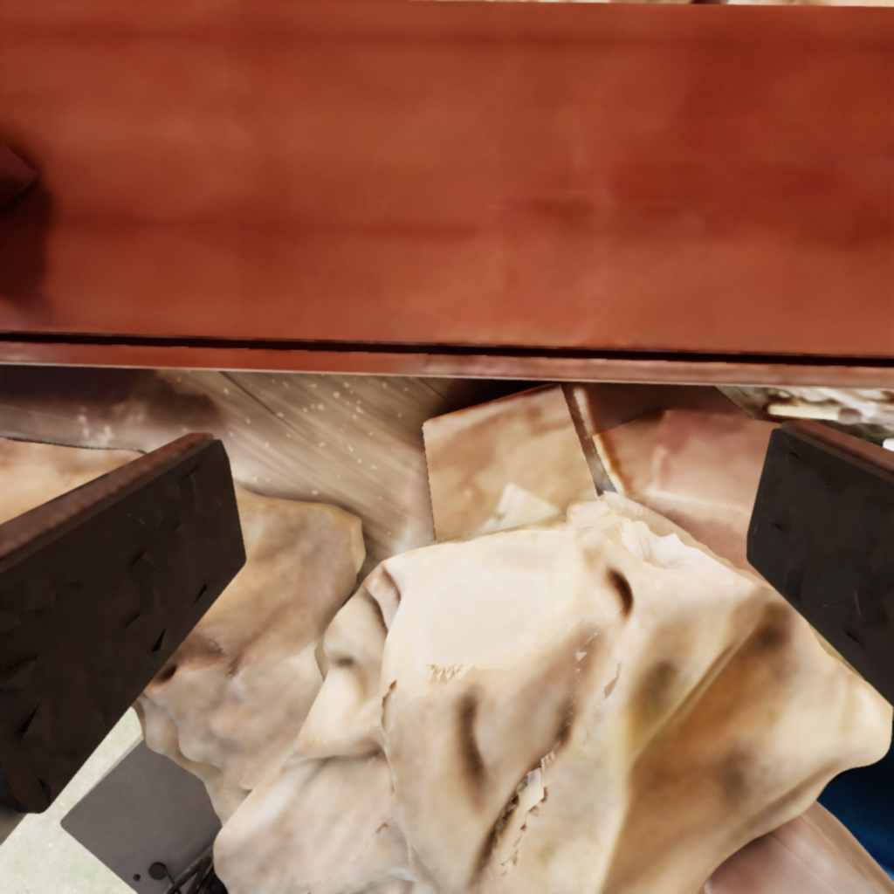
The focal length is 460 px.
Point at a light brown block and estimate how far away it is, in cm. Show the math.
Location: (525, 481)
Edge pixels: (428, 487), (579, 442)
Apparent size = √((579 - 428)² + (487 - 442)²) = 158 px
Real size ≈ 6.2 cm
Depth = focal length · real size / apparent size = 460 · 6.2 / 158 = 18.1 cm
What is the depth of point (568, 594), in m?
0.12
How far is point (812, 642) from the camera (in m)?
0.14
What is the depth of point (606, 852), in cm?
10.8
